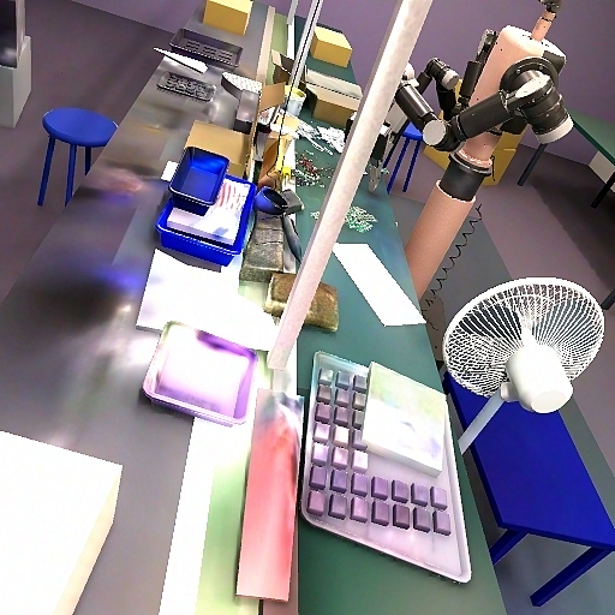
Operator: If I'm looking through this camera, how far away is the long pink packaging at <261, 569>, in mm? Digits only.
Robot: 871
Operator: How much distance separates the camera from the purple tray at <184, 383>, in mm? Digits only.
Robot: 1129
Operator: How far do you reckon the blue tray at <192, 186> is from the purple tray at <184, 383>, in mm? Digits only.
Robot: 675
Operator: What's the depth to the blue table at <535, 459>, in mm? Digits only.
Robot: 1726
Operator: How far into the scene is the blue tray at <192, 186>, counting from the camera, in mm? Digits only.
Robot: 1576
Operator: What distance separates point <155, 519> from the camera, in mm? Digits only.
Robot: 901
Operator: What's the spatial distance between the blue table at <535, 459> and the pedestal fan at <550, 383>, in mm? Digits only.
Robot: 546
